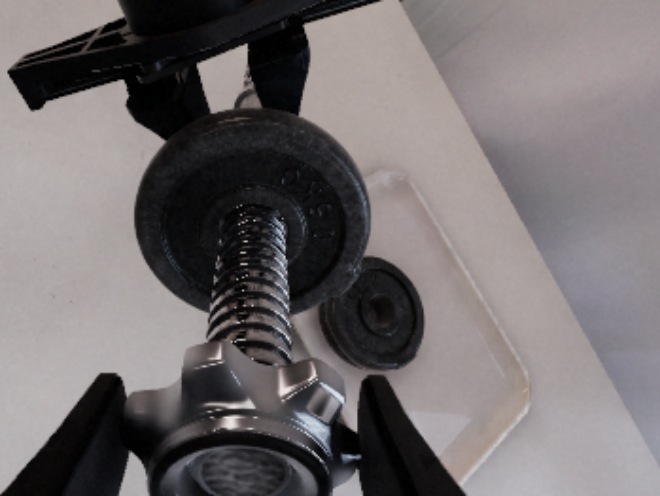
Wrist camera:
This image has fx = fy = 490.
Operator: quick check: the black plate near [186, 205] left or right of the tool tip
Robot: Left
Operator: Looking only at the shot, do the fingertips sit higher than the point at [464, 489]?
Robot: Yes
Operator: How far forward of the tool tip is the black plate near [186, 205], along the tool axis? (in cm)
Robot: 7.9cm
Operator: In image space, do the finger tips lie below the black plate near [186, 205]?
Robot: Yes
